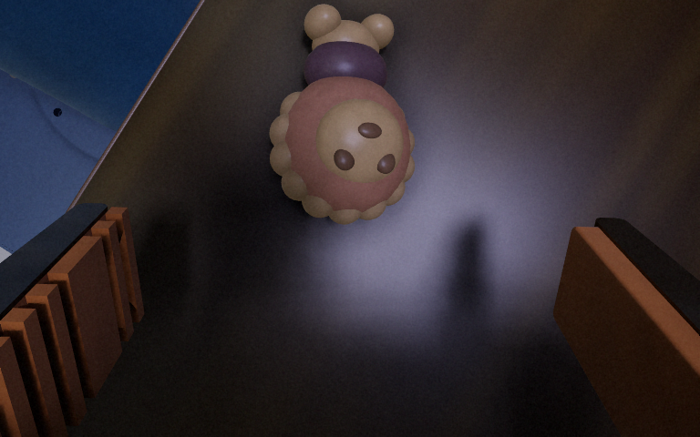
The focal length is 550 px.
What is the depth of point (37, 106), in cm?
57.5
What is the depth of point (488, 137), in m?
0.118
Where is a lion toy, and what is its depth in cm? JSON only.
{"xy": [353, 175], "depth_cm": 9.7}
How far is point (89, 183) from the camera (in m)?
0.117
